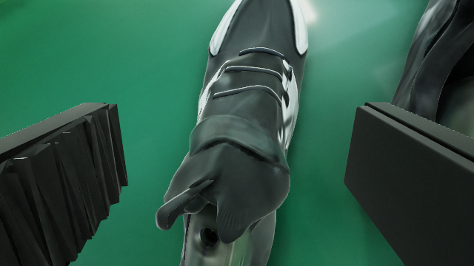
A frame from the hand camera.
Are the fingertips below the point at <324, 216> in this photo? no
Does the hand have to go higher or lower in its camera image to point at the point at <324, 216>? down
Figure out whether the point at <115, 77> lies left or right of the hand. left
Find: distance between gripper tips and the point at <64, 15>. roughly 316 millimeters
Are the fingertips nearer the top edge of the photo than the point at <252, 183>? yes
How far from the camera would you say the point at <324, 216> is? roughly 195 millimeters
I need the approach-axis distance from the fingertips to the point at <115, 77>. roughly 189 millimeters
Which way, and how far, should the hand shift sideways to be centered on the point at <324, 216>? 68 millimeters right
